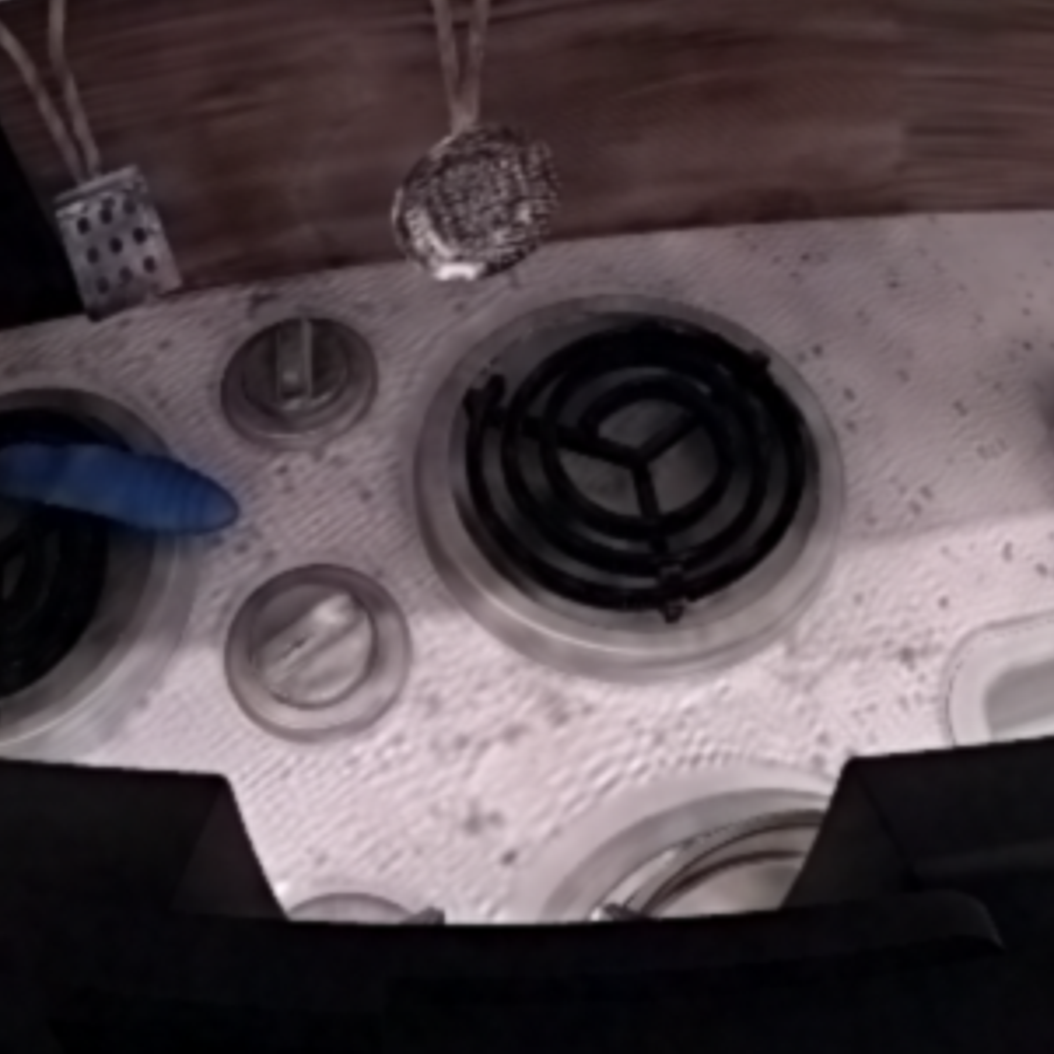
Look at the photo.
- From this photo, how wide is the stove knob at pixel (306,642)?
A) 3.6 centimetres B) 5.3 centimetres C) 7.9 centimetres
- A)
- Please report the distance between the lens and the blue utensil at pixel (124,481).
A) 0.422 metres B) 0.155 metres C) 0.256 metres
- C)
